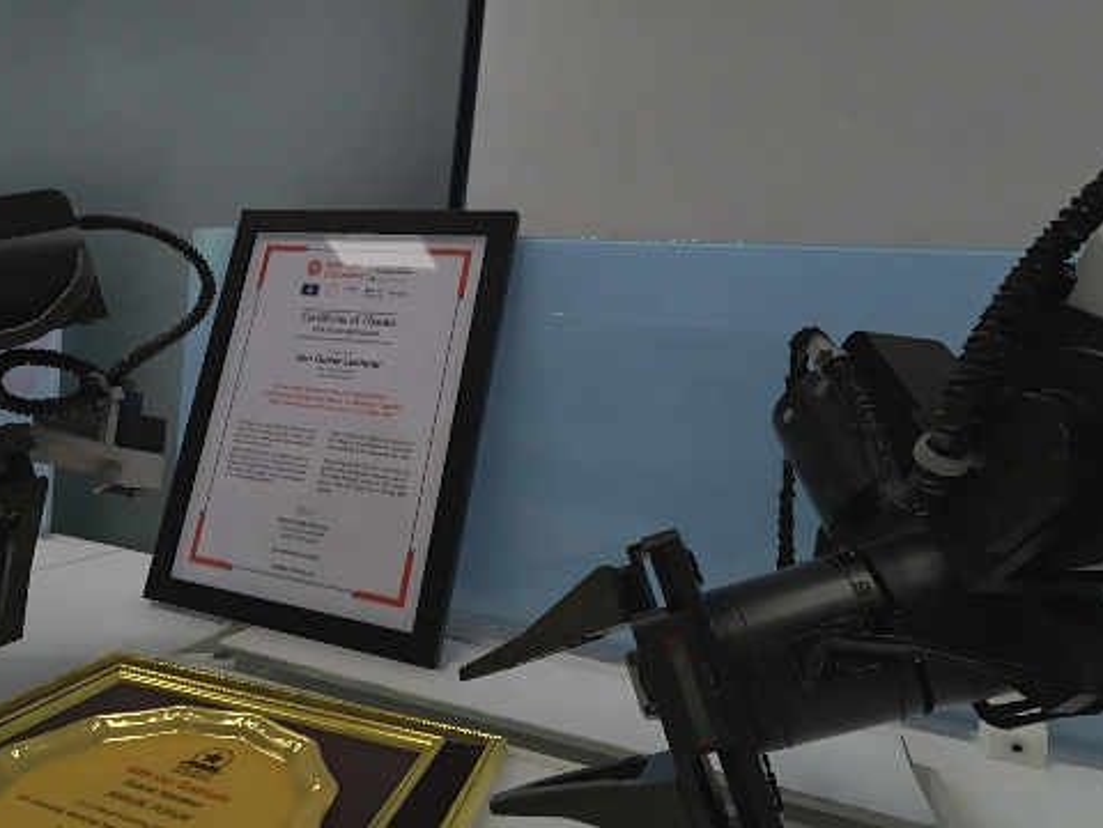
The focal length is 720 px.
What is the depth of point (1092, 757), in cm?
43.1
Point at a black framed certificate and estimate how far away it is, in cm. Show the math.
Position in the image: (345, 339)
Opposite edges: (289, 634), (396, 209)
Span in the image = √((396 - 289)² + (634 - 209)²) = 438 px
Physical span ≈ 33.2 cm
Depth = focal length × physical span / span in the image = 720 × 33.2 / 438 = 54.6 cm
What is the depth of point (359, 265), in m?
0.57
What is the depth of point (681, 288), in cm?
50.8
